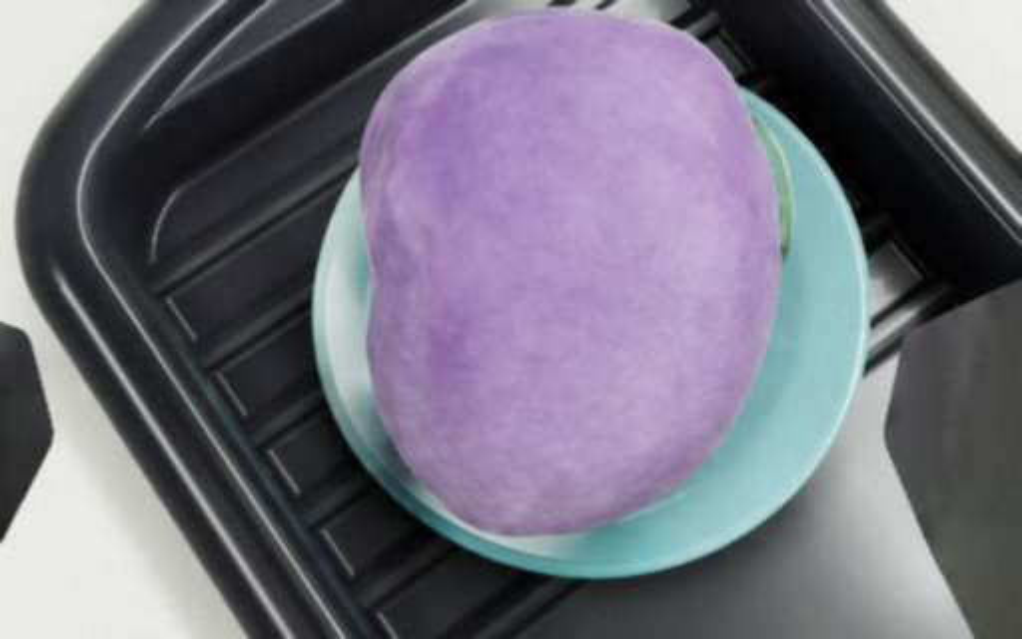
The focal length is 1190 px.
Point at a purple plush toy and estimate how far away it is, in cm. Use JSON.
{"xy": [515, 218], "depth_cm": 16.3}
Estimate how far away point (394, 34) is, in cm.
23.9
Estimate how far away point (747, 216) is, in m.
0.171
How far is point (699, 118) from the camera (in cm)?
17.2
